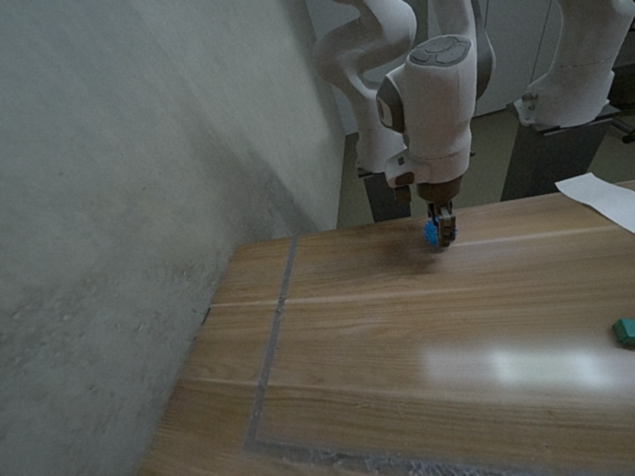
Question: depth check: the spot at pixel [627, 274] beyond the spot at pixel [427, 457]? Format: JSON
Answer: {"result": true}

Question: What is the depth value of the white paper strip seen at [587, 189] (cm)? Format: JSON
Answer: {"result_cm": 49.8}

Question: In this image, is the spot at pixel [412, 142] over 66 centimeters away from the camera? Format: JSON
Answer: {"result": false}

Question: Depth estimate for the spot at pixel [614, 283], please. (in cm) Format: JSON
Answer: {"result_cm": 37.7}

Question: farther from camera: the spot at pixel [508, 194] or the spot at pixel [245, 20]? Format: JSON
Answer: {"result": "spot at pixel [245, 20]"}

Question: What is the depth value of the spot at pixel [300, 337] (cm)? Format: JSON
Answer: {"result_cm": 50.0}

